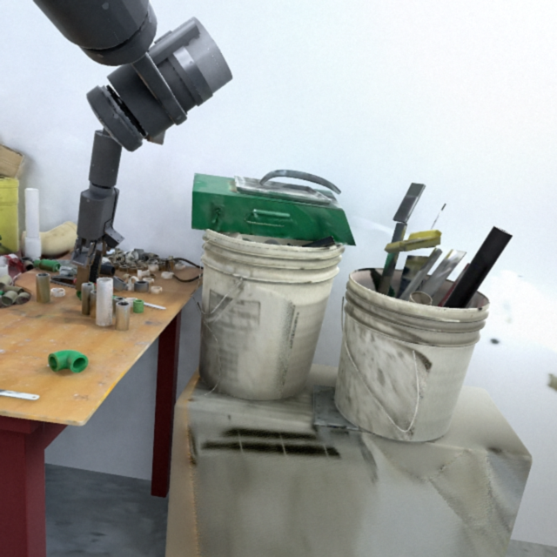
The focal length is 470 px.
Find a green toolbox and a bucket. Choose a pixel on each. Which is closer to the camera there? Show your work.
Green toolbox: pixel (282, 223), depth ~ 106.0 cm
Bucket: pixel (407, 361), depth ~ 91.7 cm
Compare the depths: 91.7 < 106.0
Closer to the camera: bucket
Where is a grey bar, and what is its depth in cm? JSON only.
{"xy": [452, 259], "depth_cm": 103.4}
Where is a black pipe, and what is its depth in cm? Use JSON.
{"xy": [486, 258], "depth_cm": 86.1}
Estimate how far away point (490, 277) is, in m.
1.294
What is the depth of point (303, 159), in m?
1.264
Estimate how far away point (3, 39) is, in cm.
126.0
